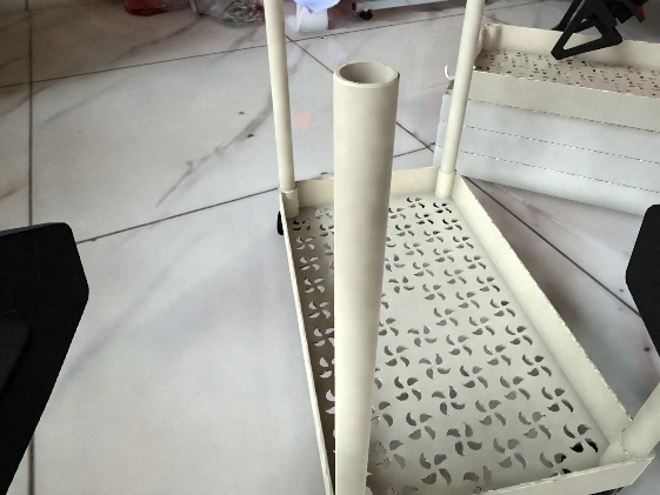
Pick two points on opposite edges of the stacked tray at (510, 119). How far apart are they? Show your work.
Actual size ~ 3.5 cm
Edge pixels: (589, 150), (595, 121)
Size in the image = sqrt((595 - 589)**2 + (150 - 121)**2) = 30 px
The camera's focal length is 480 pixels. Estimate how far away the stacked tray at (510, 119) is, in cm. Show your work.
Distance from the camera = focal length * actual size / size in the image = 480 * 3.5 / 30 = 56.0 cm
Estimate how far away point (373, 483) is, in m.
0.296
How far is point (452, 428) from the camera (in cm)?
32.4
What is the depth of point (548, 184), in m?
0.592
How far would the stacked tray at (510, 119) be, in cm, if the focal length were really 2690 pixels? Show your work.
Distance from the camera = focal length * actual size / size in the image = 2690 * 3.5 / 30 = 313.8 cm
